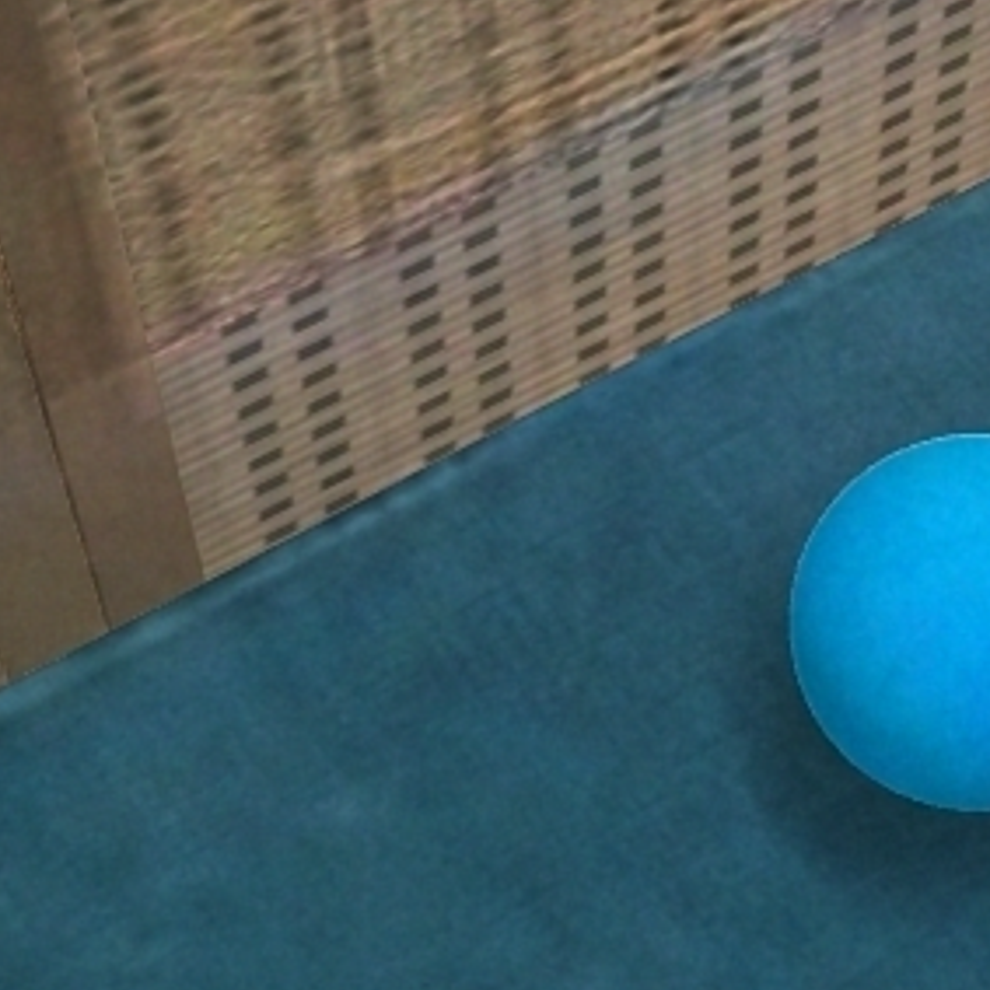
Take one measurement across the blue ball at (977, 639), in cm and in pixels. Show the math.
True size ~ 6.4 cm
Endpoints: (977, 433), (977, 810)
Size in the image = 810 - 433 = 377 px
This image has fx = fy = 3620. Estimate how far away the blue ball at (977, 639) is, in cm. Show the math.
Depth = focal length * true size / size in the image = 3620 * 6.4 / 377 = 61.5 cm
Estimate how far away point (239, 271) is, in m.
1.075
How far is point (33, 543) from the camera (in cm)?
111.1
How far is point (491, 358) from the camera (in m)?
1.194
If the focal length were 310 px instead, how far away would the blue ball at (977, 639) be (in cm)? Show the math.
Depth = focal length * true size / size in the image = 310 * 6.4 / 377 = 5.3 cm
